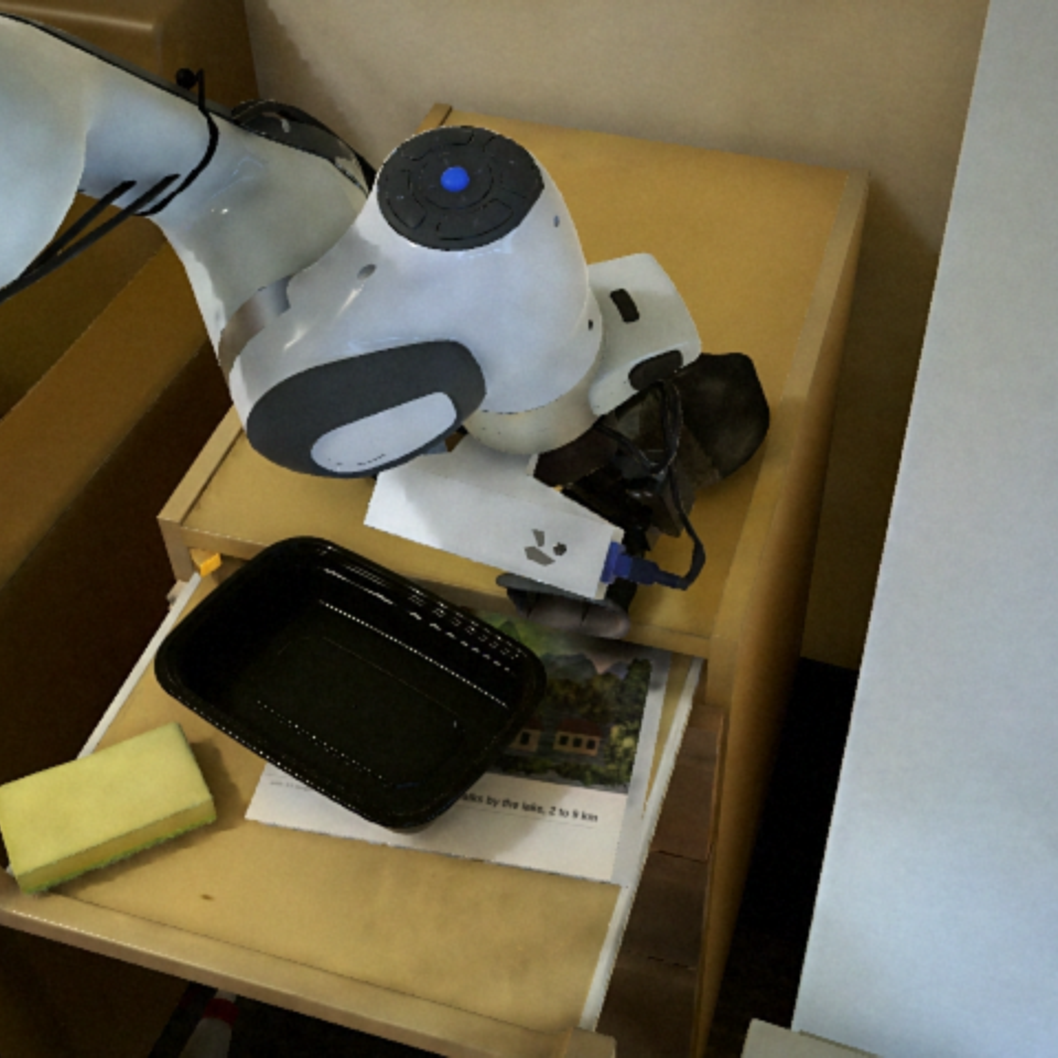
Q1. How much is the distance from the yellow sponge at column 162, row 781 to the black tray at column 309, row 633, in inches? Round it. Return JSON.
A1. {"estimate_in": 6}

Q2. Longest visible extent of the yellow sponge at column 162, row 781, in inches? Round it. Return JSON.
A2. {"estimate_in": 5}

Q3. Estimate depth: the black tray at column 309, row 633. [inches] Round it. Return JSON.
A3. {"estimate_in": 39}

